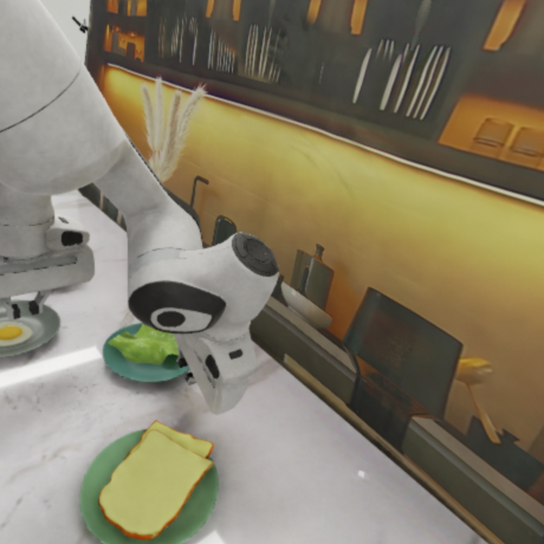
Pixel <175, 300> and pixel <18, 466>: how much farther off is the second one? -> Estimated 10.4 cm.
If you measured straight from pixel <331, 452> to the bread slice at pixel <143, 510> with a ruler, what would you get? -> Around 31.3 cm.
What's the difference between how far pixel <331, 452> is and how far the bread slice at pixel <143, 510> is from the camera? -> by 17.5 cm
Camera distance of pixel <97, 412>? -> 66.0 cm.
